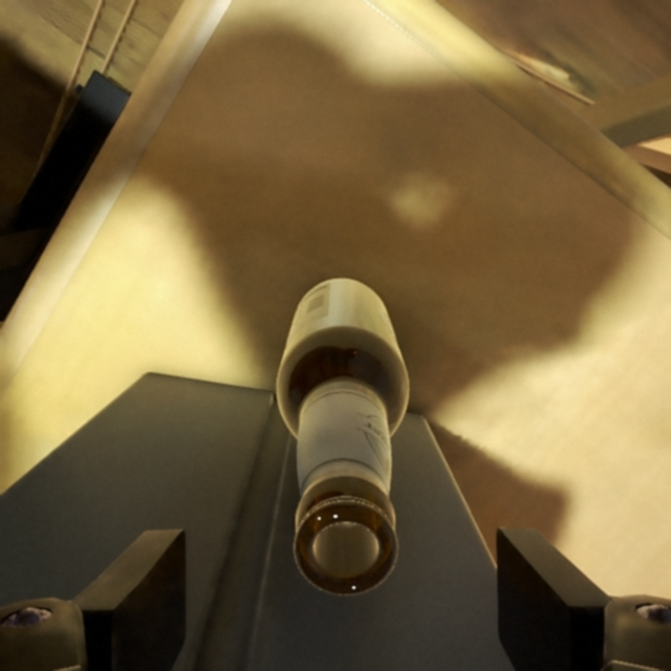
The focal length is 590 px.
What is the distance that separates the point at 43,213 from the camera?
3.427 feet

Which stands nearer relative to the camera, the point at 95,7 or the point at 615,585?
the point at 615,585

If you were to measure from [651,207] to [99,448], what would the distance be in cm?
33.3

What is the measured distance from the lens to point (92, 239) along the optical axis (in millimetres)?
358

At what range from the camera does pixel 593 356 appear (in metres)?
0.377

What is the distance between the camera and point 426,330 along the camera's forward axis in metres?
0.373

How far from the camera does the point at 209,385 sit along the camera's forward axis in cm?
37.4

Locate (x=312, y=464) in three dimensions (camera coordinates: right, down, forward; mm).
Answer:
(-7, 38, 173)

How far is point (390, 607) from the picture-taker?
7.81 inches

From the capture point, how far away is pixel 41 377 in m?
0.382

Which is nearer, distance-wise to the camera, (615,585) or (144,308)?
(144,308)

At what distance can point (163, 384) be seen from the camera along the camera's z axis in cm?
36.2

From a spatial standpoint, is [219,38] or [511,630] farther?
[219,38]

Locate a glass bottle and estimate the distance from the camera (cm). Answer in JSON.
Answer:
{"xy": [323, 374], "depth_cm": 22.6}

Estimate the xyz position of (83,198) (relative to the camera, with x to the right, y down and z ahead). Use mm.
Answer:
(-151, -82, 354)

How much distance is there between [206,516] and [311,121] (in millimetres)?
224

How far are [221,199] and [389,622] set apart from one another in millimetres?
251

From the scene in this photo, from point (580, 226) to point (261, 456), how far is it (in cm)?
23.0
